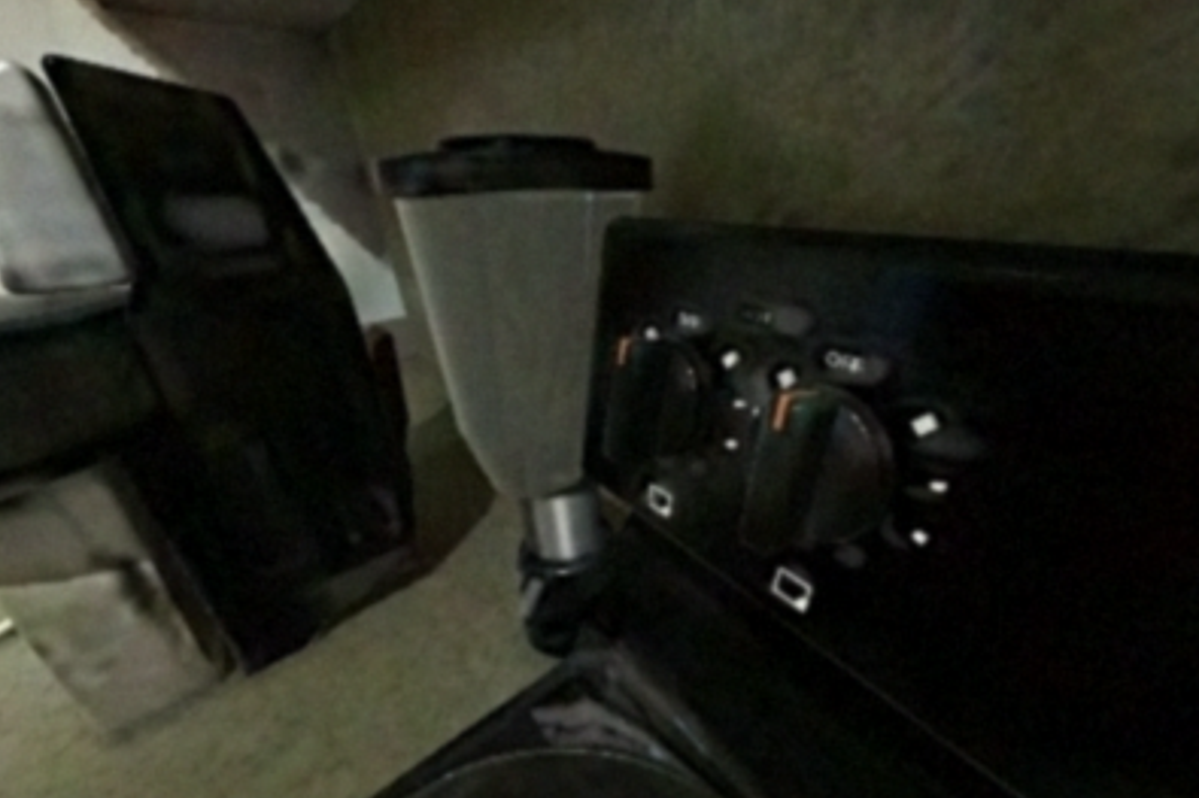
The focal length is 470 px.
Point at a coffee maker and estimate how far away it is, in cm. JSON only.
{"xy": [77, 447], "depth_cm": 25.1}
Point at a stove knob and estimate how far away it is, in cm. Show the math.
Position in the image: (839, 474)
Edges: (814, 543), (824, 385)
Span in pixels = √((824 - 814)² + (543 - 385)²) = 158 px
Real span ≈ 5.1 cm
Depth = focal length × real span / span in pixels = 470 × 5.1 / 158 = 15.2 cm
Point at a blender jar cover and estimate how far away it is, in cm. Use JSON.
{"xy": [462, 177], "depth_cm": 20.0}
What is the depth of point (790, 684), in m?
0.231
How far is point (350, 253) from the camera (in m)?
0.946
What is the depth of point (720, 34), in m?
0.265
